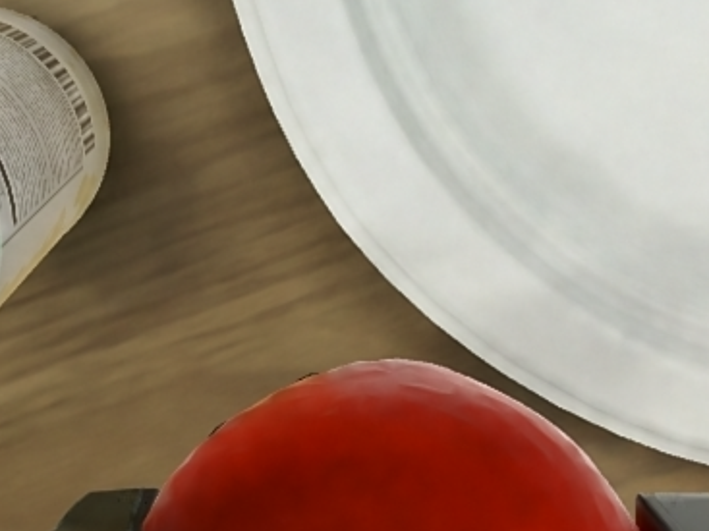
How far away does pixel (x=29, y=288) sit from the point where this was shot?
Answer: It's about 249 mm away.
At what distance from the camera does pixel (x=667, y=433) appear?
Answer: Roughly 229 mm.
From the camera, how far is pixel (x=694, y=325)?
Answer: Depth: 231 mm.
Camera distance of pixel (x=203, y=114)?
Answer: Roughly 239 mm from the viewpoint.
